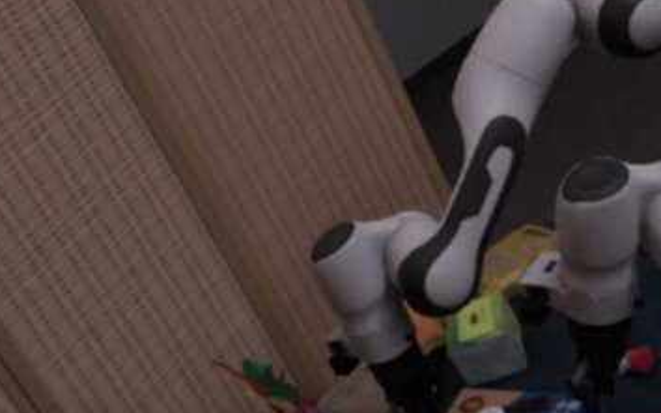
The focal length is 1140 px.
farther of the spot at pixel (568,227) and the spot at pixel (419,335) = The spot at pixel (419,335)
measured depth of the tissue box at pixel (473,341) = 1.67 meters
shallower of the spot at pixel (286,103) and the spot at pixel (555,70) = The spot at pixel (555,70)
